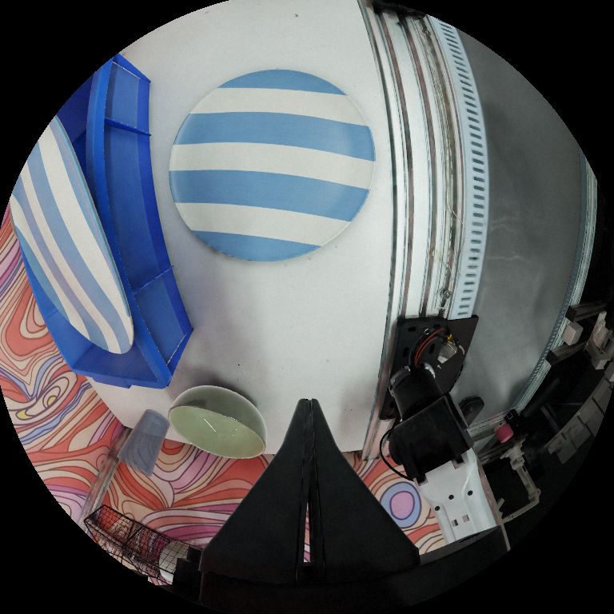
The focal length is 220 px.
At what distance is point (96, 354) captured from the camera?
0.214 metres

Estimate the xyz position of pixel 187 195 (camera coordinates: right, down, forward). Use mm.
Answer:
(-121, -113, 178)

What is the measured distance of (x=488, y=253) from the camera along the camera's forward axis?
0.209 metres

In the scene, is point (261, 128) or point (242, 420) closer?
point (261, 128)

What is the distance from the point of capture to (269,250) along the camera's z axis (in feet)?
0.672

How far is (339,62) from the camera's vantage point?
0.383 feet

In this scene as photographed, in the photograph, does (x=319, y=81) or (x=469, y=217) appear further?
(x=469, y=217)

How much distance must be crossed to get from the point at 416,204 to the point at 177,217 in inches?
10.02

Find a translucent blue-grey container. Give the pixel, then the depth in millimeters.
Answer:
(133, 451), 257 millimeters

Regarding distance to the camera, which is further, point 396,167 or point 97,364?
point 97,364

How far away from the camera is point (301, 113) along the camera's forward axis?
14.5cm

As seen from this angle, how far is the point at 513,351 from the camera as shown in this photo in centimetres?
28.7

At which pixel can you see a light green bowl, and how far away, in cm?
(207, 429), 31.9 cm

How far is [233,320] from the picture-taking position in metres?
0.251

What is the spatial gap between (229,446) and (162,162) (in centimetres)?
42.9

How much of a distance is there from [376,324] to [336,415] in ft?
0.601

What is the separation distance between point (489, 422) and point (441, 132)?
69.3 centimetres

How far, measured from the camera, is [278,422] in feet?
1.135

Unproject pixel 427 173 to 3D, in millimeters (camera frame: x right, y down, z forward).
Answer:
(125, -139, 174)
